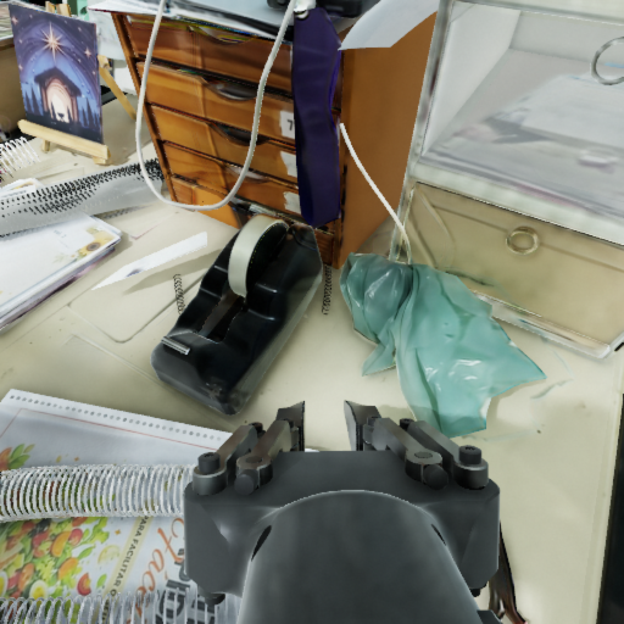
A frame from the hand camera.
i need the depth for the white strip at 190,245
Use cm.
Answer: 43.7 cm.
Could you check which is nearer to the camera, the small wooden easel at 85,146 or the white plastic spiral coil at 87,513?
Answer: The white plastic spiral coil.
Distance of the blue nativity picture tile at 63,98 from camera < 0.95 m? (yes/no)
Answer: Yes.
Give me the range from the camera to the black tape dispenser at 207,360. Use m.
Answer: 0.317 m.
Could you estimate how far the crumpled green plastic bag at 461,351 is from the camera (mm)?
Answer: 306 mm.
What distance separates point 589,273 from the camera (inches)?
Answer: 13.4 in.
